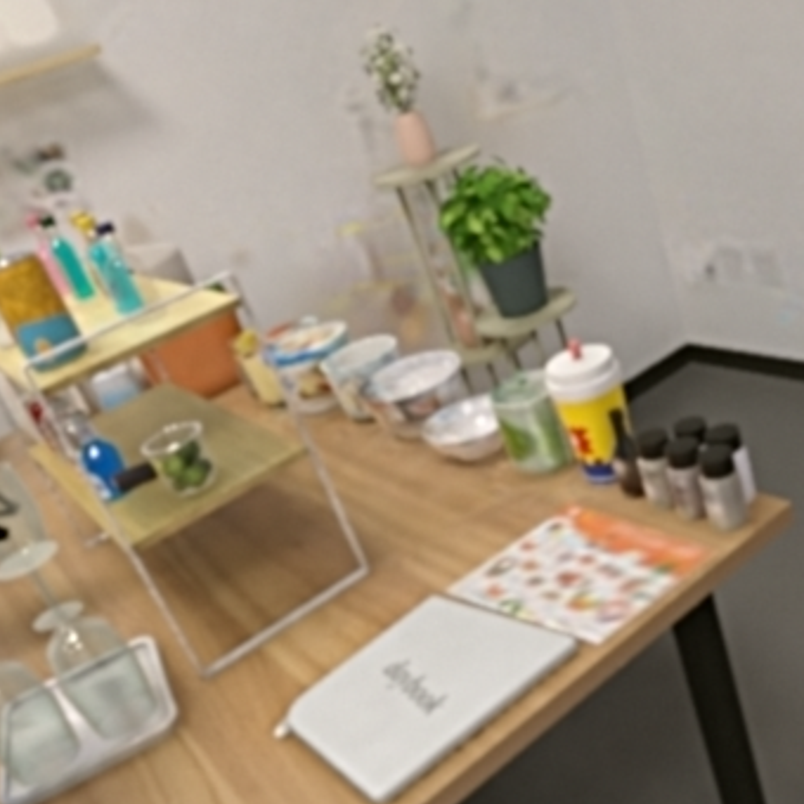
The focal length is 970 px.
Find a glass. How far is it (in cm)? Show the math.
Location: (79, 642)
Opposite edges: (26, 548), (133, 732)
Size in pixels = sqrt((133 - 26)^2 + (732 - 548)^2) = 213 px
Physical size ≈ 20.9 cm
Distance from the camera = focal length * physical size / size in pixels = 970 * 20.9 / 213 = 95.2 cm
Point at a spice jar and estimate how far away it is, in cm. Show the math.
Location: (724, 500)
Opposite edges: (712, 444), (733, 531)
Size in pixels = sqrt((733 - 712)^2 + (531 - 444)^2) = 89 px
Physical size ≈ 9.2 cm
Distance from the camera = focal length * physical size / size in pixels = 970 * 9.2 / 89 = 100.3 cm
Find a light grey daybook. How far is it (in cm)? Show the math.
Location: (429, 712)
Opposite edges: (326, 763), (509, 617)
Size in pixels = sqrt((509 - 326)^2 + (763 - 617)^2) = 234 px
Physical size ≈ 21.5 cm
Distance from the camera = focal length * physical size / size in pixels = 970 * 21.5 / 234 = 89.1 cm
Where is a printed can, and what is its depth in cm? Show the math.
Location: (22, 301)
Opposite edges: (0, 318), (56, 288)
Size in pixels = sqrt((56 - 0)^2 + (318 - 288)^2) = 64 px
Physical size ≈ 5.6 cm
Distance from the camera = focal length * physical size / size in pixels = 970 * 5.6 / 64 = 84.9 cm
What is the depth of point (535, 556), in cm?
104.2
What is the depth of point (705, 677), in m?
1.090
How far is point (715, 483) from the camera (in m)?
0.956
